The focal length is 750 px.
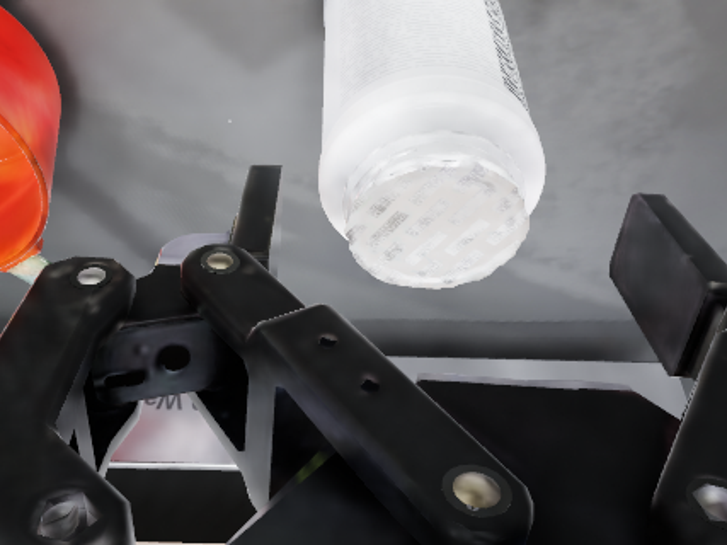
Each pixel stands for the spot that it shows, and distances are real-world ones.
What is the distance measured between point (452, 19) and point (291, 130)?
10.6 cm

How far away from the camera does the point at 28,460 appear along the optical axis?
0.08 meters

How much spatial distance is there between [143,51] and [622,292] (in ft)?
0.57

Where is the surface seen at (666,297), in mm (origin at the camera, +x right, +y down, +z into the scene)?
(57, 5, 144)

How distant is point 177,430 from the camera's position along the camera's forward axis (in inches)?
12.33

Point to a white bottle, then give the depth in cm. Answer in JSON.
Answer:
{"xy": [395, 131], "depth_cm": 16.2}

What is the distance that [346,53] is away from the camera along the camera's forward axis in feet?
0.61

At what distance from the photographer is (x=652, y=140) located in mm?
282

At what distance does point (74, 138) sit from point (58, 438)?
0.22m

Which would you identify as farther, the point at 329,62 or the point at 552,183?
the point at 552,183

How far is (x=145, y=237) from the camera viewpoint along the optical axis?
0.32 meters

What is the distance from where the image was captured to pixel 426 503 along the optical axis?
74 millimetres

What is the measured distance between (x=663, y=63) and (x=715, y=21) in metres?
0.02

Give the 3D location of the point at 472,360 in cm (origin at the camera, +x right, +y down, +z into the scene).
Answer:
(4.9, 4.0, 34.4)

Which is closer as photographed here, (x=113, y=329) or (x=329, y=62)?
(x=113, y=329)

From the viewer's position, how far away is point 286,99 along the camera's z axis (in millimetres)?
264

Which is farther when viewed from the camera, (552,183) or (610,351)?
(610,351)

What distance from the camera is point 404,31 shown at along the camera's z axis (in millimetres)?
176
